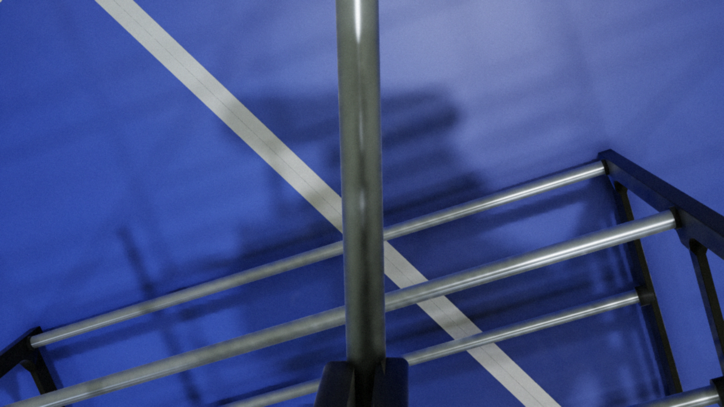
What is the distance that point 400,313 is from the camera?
504 mm

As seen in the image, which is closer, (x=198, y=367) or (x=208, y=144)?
(x=208, y=144)

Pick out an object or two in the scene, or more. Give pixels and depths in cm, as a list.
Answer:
- black rack (625,175): 40.8 cm
- grey metal rod (357,288): 15.2 cm

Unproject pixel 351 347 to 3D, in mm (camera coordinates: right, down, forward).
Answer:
(-2, 30, 155)

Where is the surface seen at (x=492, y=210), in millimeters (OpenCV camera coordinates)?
(85, 4, 484)

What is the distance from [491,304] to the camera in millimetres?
498

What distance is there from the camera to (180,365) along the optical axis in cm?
35.8

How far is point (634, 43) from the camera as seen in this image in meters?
0.455

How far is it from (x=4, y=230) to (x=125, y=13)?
0.175 metres

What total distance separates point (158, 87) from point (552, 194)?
263 mm

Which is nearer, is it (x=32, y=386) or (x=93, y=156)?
(x=93, y=156)

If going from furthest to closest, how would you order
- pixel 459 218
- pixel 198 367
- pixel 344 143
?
pixel 198 367, pixel 459 218, pixel 344 143

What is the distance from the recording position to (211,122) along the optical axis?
0.486 metres

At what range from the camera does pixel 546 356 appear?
0.502m

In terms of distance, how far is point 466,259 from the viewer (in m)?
0.492

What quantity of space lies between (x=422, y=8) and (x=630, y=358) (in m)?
0.267

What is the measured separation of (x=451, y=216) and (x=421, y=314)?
0.256 feet

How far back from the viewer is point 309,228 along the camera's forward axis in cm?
49.6
